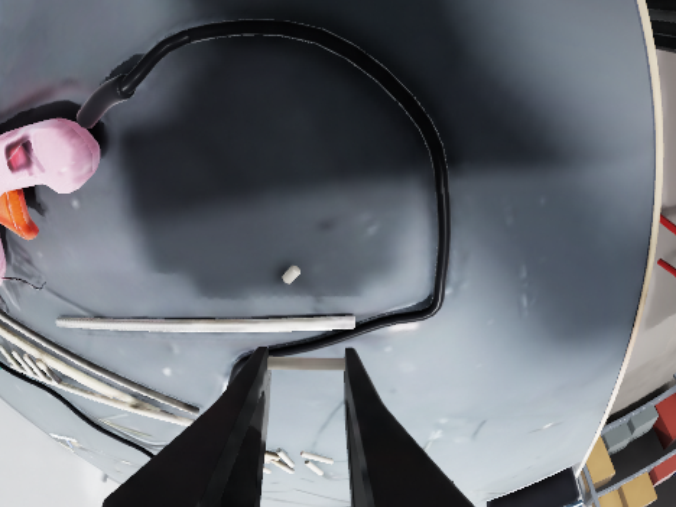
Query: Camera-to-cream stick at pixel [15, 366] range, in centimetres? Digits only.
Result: 19
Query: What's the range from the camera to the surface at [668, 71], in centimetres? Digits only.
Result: 65
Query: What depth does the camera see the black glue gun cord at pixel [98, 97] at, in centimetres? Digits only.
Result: 8
